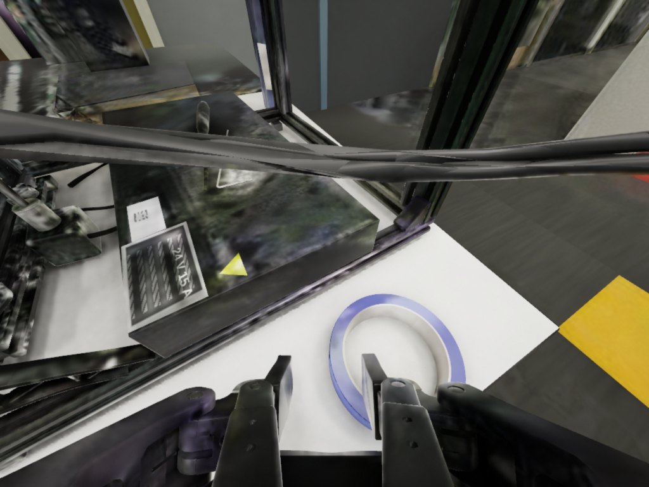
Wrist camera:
1. What's the range from the camera to the blue tape roll at <449, 352>?
(A) 18.1 centimeters (B) 133.3 centimeters (C) 68.6 centimeters (D) 35.3 centimeters
(A) 18.1 centimeters
2. Could you tell me how far apart the blue tape roll at <449, 352> and point <66, 279> really are?
(A) 37.8 centimeters (B) 17.1 centimeters (C) 56.1 centimeters (D) 25.5 centimeters
(A) 37.8 centimeters
3. Which is nearer to us in this shot, point <538, 380> or point <6, 456>?
(A) point <6, 456> (B) point <538, 380>
(A) point <6, 456>
4. What is the true 3D distance from point <6, 456> to point <542, 420>?
(A) 9.7 centimeters (B) 16.4 centimeters (C) 27.9 centimeters
(C) 27.9 centimeters
5. Which is nearer to us in this shot, point <542, 420> or point <75, 293>?
(A) point <75, 293> (B) point <542, 420>
(B) point <542, 420>
6. Along the viewing direction, how far away is point <382, 298>?
(A) 31.8 centimeters (B) 48.0 centimeters (C) 21.1 centimeters
(C) 21.1 centimeters
7. Find out if point <66, 279> is farther than 55 centimeters from the camera
(A) No (B) Yes
(A) No
8. What is the direct line distance between point <436, 116> and point <538, 380>?
(A) 126.9 centimeters (B) 85.4 centimeters
(A) 126.9 centimeters
